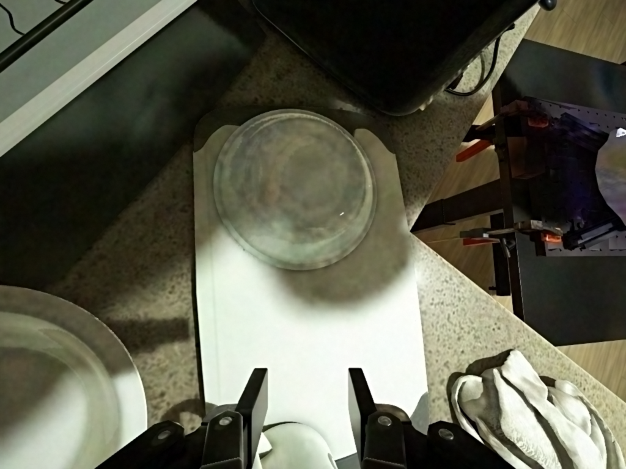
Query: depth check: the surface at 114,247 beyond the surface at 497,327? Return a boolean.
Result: false
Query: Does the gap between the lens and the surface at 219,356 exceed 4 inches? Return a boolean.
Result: true
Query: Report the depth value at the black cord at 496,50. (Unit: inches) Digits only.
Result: 14.7
